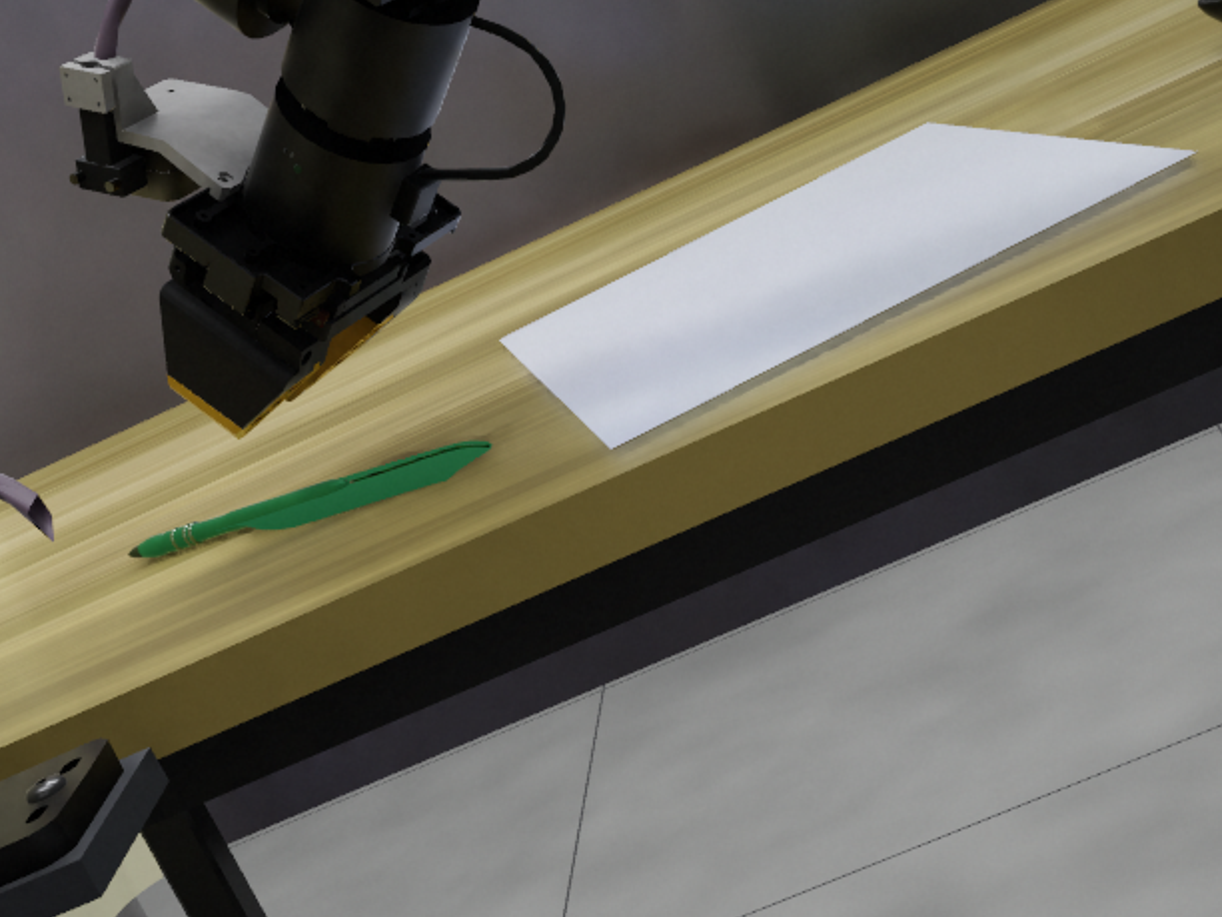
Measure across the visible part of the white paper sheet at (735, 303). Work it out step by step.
Actual size ≈ 21.3 cm
Edges: (555, 395), (1062, 137)
Apparent size = √((1062 - 555)² + (395 - 137)²) = 569 px
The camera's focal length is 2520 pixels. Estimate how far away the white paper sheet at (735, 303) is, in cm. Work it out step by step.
Depth = focal length · actual size / apparent size = 2520 · 21.3 / 569 = 94.3 cm
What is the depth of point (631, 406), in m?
0.855
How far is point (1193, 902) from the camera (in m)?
1.954
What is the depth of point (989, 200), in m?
0.898
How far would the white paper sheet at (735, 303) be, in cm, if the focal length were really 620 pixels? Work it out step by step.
Depth = focal length · actual size / apparent size = 620 · 21.3 / 569 = 23.2 cm
